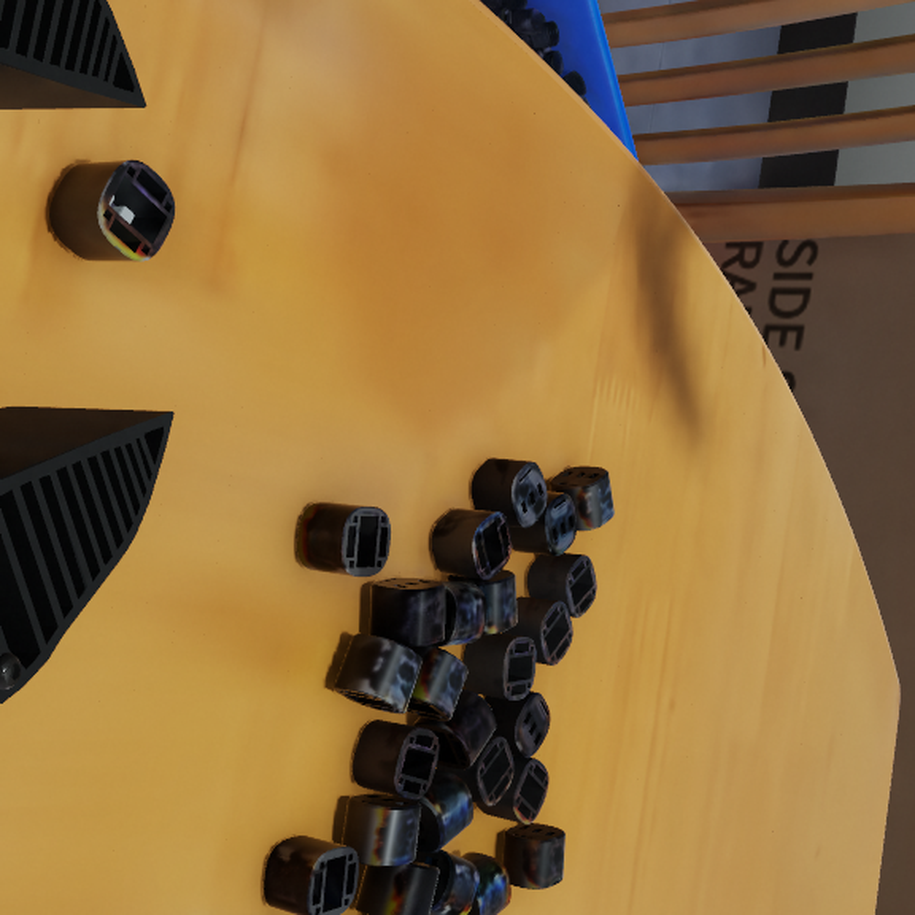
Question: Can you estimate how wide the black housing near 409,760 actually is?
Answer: Looks like 1.9 centimetres.

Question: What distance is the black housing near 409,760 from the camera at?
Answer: Its depth is about 31.7 centimetres.

